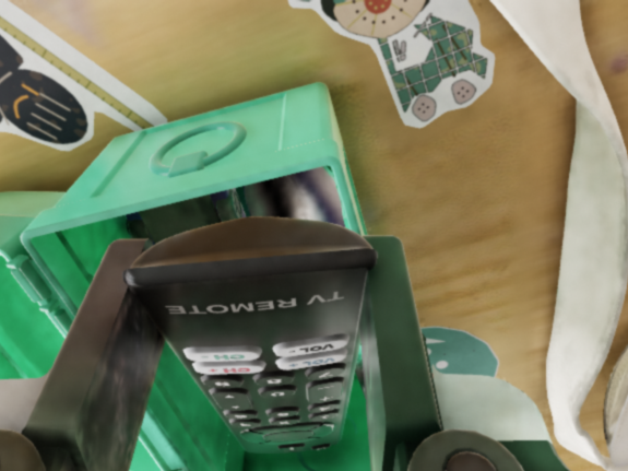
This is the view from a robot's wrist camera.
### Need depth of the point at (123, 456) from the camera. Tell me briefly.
Approximately 8.1 centimeters.

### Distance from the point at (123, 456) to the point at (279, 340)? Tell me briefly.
Just about 3.3 centimeters.

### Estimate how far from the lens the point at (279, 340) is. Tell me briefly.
10.4 centimeters or so.

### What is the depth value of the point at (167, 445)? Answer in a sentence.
It's roughly 17.5 centimeters from the lens.

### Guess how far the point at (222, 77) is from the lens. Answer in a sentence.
The camera is 16.9 centimeters from the point at (222, 77).

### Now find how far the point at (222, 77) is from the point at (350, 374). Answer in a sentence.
My estimate is 9.3 centimeters.

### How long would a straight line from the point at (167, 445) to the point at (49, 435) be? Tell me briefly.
Roughly 11.9 centimeters.

